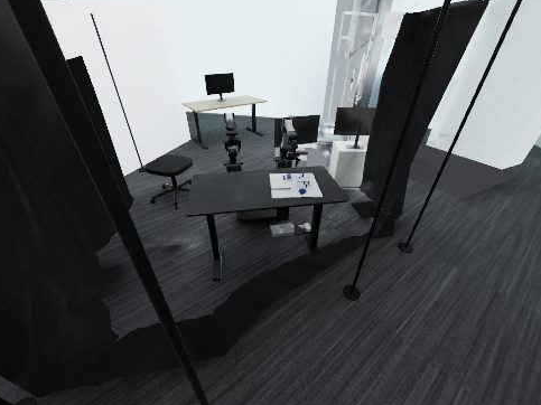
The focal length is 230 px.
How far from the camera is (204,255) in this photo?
2276 mm

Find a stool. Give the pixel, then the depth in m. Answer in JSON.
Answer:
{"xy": [180, 163], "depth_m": 2.861}

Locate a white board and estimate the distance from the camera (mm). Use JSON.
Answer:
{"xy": [279, 185], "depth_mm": 1883}

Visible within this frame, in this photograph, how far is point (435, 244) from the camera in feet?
7.942

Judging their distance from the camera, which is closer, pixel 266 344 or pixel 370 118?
pixel 266 344

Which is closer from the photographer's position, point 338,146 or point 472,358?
point 472,358

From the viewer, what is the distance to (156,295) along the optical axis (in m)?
0.424

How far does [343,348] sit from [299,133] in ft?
6.999

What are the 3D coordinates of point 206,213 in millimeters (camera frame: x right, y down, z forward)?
(-438, 70, 1604)

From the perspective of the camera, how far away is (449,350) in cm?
158.6

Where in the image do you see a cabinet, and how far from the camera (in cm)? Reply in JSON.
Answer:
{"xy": [336, 165], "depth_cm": 316.3}

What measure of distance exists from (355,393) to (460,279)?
4.680 feet

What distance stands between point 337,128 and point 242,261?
6.804 feet

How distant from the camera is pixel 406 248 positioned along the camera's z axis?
2.352m

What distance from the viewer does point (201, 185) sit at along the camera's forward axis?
1.915 metres

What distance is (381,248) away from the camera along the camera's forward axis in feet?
7.755

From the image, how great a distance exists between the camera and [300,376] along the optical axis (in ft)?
4.788

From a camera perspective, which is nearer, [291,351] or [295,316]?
[291,351]

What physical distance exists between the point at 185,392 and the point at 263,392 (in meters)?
0.463

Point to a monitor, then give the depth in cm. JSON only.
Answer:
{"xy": [357, 124], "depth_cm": 294.7}

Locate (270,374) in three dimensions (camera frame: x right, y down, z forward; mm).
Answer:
(-2, 1071, 1468)
